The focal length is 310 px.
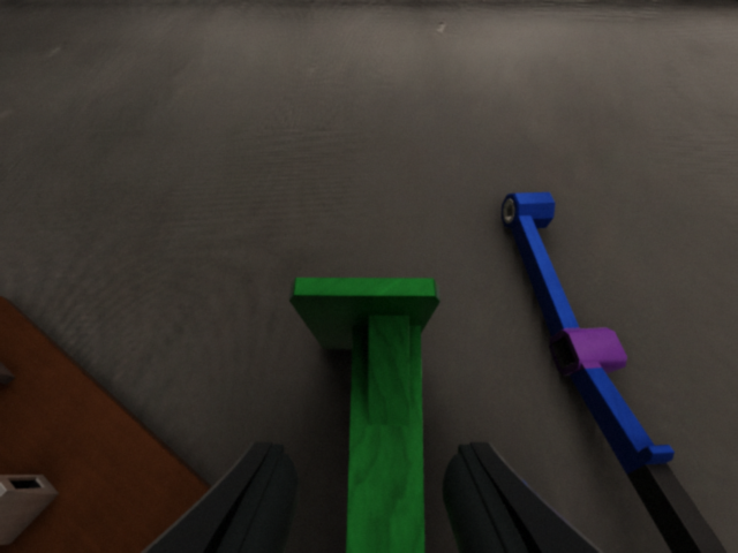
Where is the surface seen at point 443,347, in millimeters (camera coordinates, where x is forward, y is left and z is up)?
(159, -39, -37)

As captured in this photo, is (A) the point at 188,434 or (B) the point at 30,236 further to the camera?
(B) the point at 30,236

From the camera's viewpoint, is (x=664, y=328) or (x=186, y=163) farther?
(x=186, y=163)

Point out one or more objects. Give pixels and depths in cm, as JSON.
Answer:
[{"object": "pillar", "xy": [378, 323], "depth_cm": 10.5}]

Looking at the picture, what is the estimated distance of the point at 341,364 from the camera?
6.09 inches

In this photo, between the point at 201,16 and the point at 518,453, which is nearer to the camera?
the point at 518,453

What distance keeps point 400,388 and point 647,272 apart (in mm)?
181

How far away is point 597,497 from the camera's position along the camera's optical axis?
0.12 m

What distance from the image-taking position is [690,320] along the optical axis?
167 millimetres

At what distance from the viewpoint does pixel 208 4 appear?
0.41 metres

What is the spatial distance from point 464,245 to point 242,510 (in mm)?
169

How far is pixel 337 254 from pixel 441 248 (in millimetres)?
66

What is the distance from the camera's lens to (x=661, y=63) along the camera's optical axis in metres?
0.33

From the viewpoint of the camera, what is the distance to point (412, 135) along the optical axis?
0.849 ft

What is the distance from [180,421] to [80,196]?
0.616 feet

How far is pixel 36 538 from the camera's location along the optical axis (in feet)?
0.37

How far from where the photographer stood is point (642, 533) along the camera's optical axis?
119 mm

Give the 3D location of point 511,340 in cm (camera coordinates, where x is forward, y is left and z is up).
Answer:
(16.1, -7.5, -3.4)
